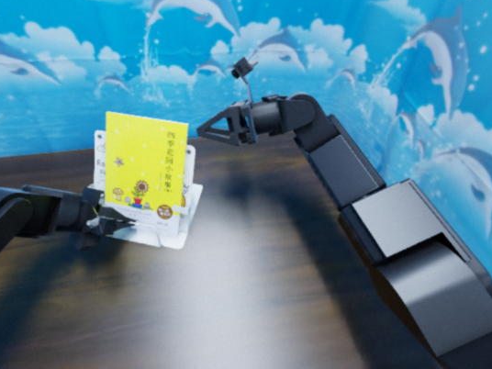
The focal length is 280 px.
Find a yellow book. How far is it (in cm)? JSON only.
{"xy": [134, 191], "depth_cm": 57.2}
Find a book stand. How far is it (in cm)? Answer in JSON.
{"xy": [136, 233], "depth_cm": 59.1}
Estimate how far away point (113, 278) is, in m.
0.529
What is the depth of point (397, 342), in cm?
47.2
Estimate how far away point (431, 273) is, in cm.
33.1
